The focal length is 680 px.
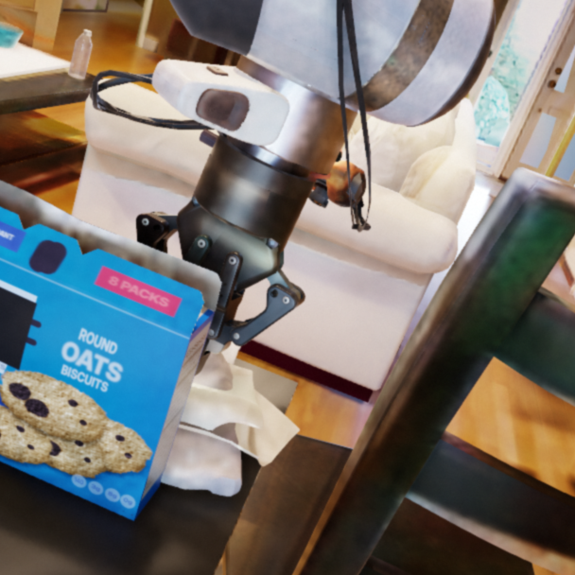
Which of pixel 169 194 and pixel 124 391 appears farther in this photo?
pixel 169 194

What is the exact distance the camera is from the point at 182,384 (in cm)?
43.4

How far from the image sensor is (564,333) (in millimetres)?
381

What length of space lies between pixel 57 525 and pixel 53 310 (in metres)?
0.14

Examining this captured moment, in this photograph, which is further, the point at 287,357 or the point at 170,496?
the point at 287,357

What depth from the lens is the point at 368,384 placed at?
6.776ft

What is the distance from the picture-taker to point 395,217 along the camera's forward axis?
1838 mm

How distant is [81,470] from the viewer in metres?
0.45

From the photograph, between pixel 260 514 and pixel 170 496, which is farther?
pixel 260 514

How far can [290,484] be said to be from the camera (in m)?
0.99

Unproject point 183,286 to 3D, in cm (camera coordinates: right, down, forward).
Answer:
(-6.0, -0.1, 40.7)

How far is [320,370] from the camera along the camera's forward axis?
211.4 centimetres

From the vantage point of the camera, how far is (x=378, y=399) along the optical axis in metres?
0.47

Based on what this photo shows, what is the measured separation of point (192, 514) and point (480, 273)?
10.31 inches

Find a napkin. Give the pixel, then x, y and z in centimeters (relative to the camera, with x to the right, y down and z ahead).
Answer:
(214, 408), at (-5.4, 9.1, 51.7)

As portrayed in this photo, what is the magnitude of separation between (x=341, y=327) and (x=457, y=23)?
66.62 inches

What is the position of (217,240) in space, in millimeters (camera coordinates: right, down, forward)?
(-49, -33, 495)

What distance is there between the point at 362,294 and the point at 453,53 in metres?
1.62

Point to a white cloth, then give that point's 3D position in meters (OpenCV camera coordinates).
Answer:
(192, 468), at (-0.067, 0.128, 0.487)
